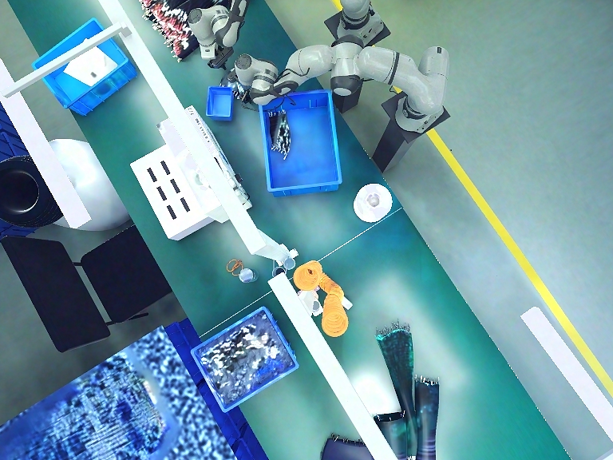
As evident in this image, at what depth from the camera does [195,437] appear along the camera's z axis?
2015 millimetres

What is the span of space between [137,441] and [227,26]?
2088mm

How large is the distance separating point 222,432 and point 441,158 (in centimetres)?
215.6

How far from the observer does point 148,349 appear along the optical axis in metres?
2.070

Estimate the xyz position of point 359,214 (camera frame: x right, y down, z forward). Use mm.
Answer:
(257, -75, 1848)

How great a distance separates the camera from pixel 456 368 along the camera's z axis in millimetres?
1765

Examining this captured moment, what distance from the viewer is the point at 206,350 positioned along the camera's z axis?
1.691 meters

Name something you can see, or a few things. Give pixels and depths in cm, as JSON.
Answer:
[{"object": "white spool", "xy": [368, 206], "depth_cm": 174.4}, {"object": "blue tray", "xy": [277, 378], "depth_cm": 164.5}, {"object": "small blue bin", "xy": [224, 97], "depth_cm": 193.0}, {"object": "orange coiled air hose", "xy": [338, 321], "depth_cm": 106.9}]

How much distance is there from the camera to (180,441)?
2015mm

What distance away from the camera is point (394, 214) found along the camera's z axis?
1.851 metres

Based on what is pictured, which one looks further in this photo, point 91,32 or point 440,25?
point 440,25

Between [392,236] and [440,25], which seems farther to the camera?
[440,25]

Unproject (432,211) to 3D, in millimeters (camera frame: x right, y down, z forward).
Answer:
(846, -126, 2569)

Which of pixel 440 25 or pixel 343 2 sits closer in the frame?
pixel 343 2

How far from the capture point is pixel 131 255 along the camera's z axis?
6.978ft

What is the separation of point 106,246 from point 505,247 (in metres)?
2.471

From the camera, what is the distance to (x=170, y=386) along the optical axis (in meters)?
2.046

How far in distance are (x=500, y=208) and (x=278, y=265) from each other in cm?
163.9
